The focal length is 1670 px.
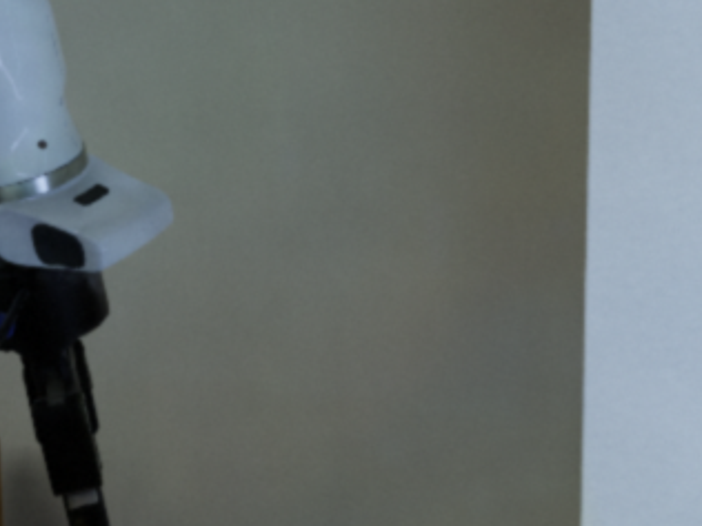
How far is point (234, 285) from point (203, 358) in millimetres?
87

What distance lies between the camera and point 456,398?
1751 mm

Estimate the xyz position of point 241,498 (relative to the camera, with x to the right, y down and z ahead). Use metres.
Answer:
(-0.118, 0.253, 1.808)

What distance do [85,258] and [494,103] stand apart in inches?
36.84

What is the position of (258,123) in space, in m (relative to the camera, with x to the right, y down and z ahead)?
(-0.099, -0.151, 1.810)

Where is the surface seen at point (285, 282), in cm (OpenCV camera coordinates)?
(-7.0, 2.1, 179.9)

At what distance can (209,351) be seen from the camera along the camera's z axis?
1.820 metres

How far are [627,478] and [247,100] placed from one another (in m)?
1.115

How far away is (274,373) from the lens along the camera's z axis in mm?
1801

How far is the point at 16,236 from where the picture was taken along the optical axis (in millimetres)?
883

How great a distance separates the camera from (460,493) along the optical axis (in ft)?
5.735

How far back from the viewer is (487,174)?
1.746 metres

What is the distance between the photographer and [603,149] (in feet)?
2.506

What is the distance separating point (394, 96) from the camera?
1.772 meters

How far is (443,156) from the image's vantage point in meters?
1.758
